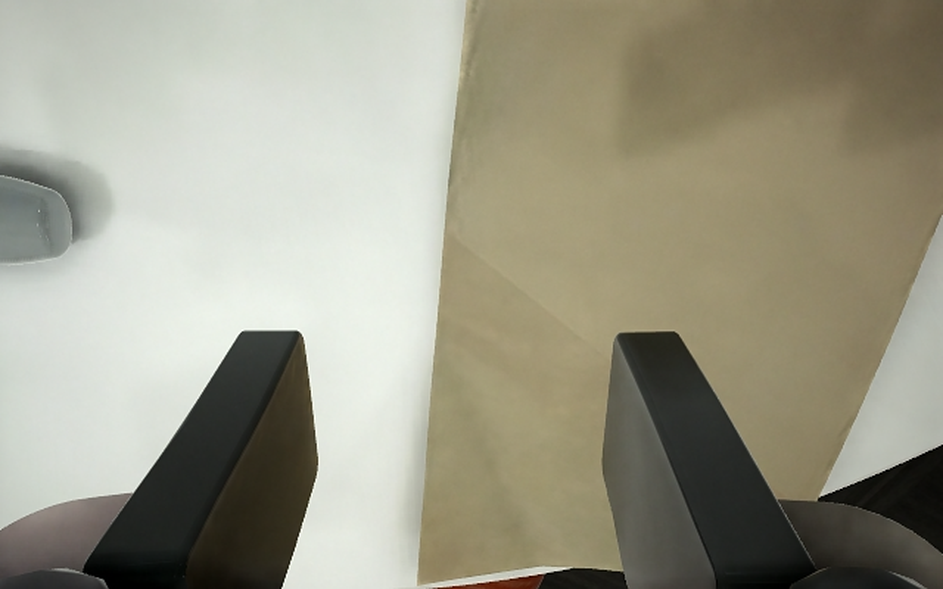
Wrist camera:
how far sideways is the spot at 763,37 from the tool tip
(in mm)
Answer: 58 to the right
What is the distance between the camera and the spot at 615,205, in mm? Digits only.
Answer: 144
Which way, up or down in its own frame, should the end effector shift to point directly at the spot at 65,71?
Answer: up
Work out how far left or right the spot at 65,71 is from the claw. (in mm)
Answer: 81 to the left
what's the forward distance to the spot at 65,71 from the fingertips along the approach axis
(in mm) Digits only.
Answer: 70
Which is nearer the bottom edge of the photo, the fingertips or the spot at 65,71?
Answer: the fingertips
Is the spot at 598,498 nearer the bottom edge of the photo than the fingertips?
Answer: yes
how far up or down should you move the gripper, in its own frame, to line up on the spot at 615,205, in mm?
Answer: 4 up
